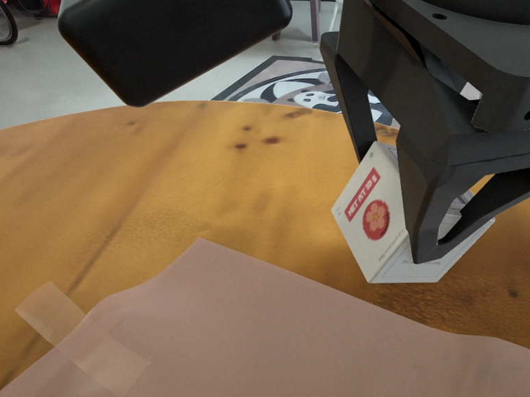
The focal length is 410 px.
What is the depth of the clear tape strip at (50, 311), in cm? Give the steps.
Real span: about 2.6 cm
Edge pixels: (31, 294), (72, 332)
Span in the image = sqrt((72 - 31)^2 + (332 - 294)^2) = 56 px
Distance = focal length * real span / span in the image = 410 * 2.6 / 56 = 19.0 cm
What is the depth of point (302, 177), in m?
0.312
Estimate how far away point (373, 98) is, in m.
1.718
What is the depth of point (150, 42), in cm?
7.8
